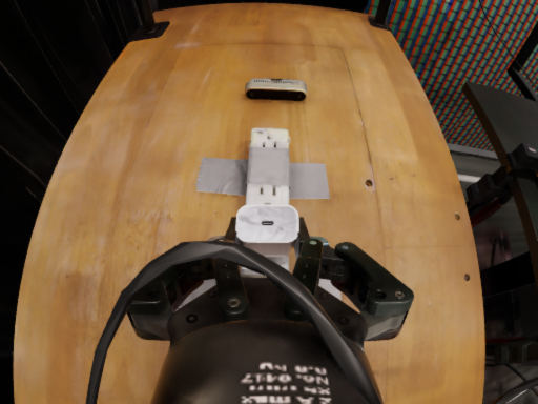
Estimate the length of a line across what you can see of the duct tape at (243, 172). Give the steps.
True span ≈ 14.9 cm
Opposite edges: (199, 167), (326, 175)
Apparent span = √((326 - 199)² + (175 - 167)²) = 127 px
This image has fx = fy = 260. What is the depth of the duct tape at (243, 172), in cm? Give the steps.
Depth = focal length · true span / apparent span = 260 · 14.9 / 127 = 30.5 cm
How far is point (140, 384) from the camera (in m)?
0.195
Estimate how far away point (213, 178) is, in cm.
29.5
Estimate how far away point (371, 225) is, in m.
0.273
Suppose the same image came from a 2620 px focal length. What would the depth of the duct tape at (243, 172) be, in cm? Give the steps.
Depth = focal length · true span / apparent span = 2620 · 14.9 / 127 = 307.4 cm
